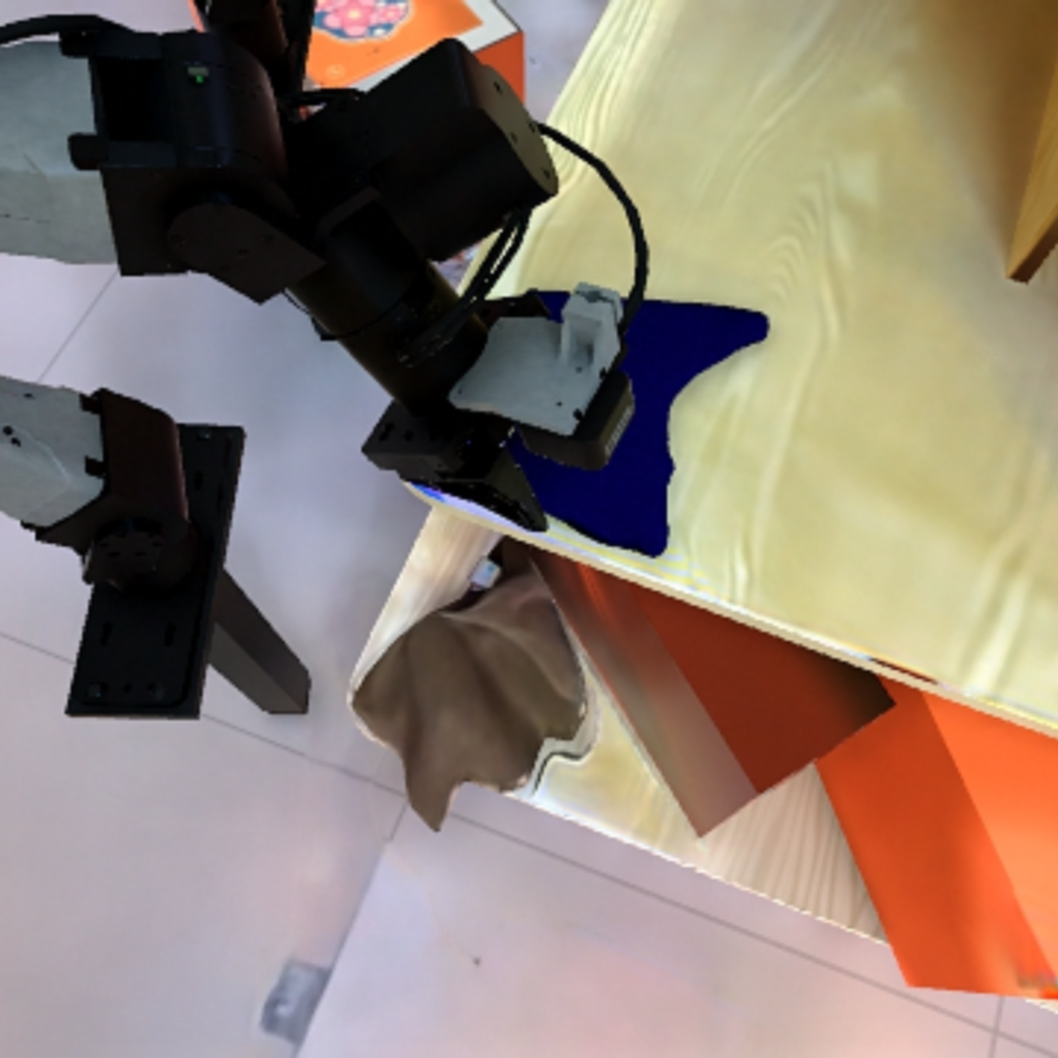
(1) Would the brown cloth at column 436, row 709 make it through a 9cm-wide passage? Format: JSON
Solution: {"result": false}
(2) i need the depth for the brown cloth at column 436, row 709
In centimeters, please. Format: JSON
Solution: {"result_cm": 87.6}
